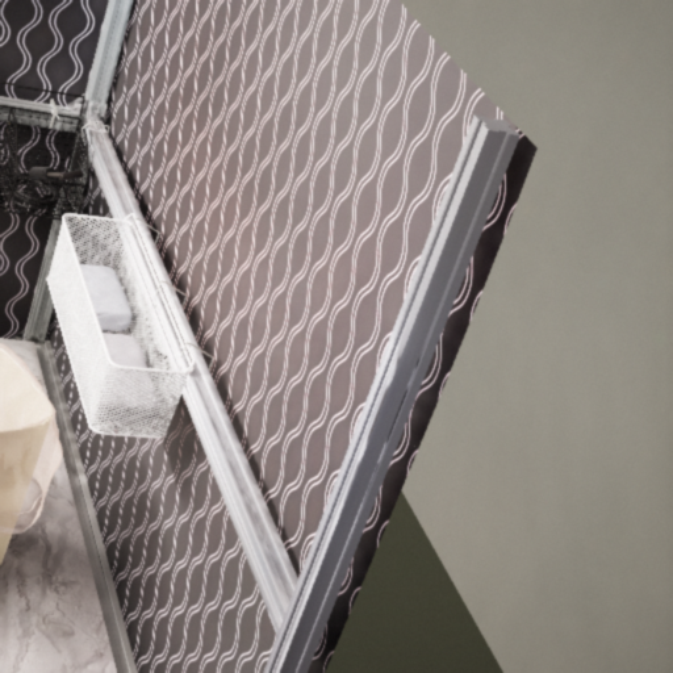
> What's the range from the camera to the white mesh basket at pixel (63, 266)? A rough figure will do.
2.0 m.
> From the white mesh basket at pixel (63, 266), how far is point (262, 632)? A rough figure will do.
0.6 m.
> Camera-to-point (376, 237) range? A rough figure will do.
1.4 m.
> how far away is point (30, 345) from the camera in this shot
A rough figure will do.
2.5 m.
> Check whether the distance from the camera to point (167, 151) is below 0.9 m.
No.
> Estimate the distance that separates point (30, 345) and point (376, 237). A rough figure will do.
1.2 m.
